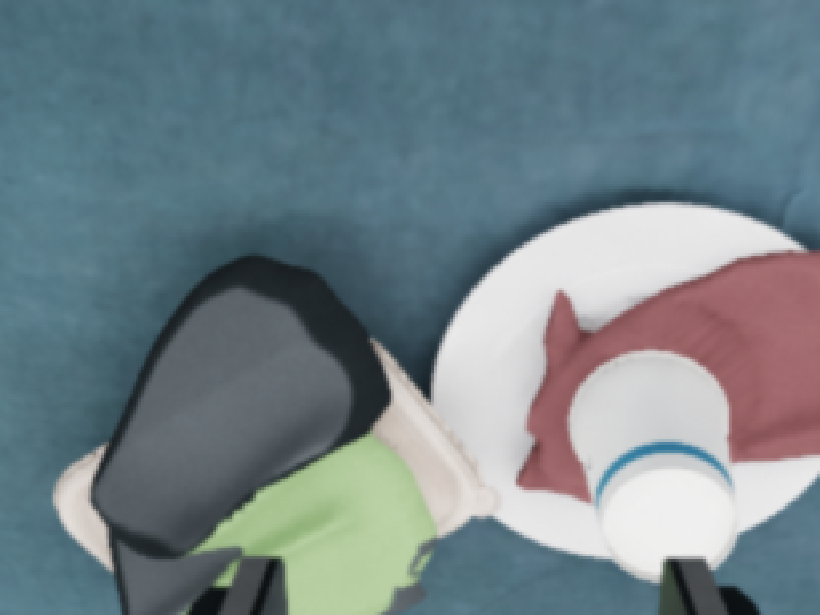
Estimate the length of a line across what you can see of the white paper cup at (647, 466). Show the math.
Physical span: about 5.7 cm
Edge pixels: (588, 481), (729, 446)
Span in pixels = sqrt((729 - 588)^2 + (481 - 446)^2) = 145 px
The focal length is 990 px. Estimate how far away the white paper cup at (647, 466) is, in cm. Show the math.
Depth = focal length * physical span / span in pixels = 990 * 5.7 / 145 = 38.9 cm
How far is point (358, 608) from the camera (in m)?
0.458
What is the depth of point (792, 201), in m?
0.436
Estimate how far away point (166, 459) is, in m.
0.412
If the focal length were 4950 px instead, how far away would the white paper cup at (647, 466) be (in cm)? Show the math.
Depth = focal length * physical span / span in pixels = 4950 * 5.7 / 145 = 194.6 cm
